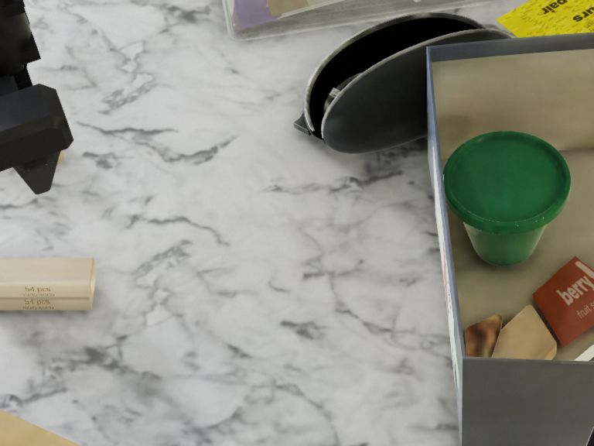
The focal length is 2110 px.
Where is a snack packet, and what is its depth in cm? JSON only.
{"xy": [576, 317], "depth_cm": 144.8}
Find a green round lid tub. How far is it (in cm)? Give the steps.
Pixel: (511, 173)
Opposite edges: (468, 236), (538, 137)
Apparent size = sqrt((538 - 468)**2 + (236 - 137)**2) = 121 px
Physical size ~ 8.4 cm
Distance = focal length * physical size / apparent size = 2110 * 8.4 / 121 = 146.5 cm
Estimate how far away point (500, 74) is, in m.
1.492
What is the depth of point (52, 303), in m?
1.478
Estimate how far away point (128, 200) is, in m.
1.548
